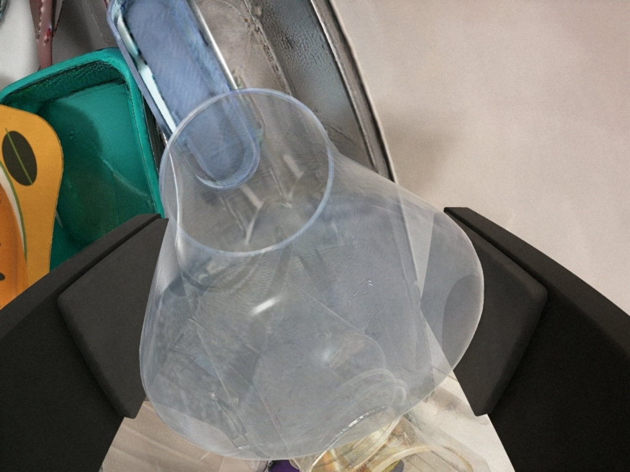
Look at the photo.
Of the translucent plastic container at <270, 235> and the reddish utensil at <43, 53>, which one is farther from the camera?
reddish utensil
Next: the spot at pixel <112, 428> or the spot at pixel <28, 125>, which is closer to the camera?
spot at pixel <112, 428>
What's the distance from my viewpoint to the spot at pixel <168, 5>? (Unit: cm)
12.4
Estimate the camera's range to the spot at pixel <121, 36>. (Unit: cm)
11.6
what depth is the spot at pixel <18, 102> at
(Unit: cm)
10.1
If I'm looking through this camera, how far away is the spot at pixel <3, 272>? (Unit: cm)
11.2
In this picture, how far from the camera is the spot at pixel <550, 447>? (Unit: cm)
2.3
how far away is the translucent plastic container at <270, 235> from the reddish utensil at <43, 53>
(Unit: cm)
24.7
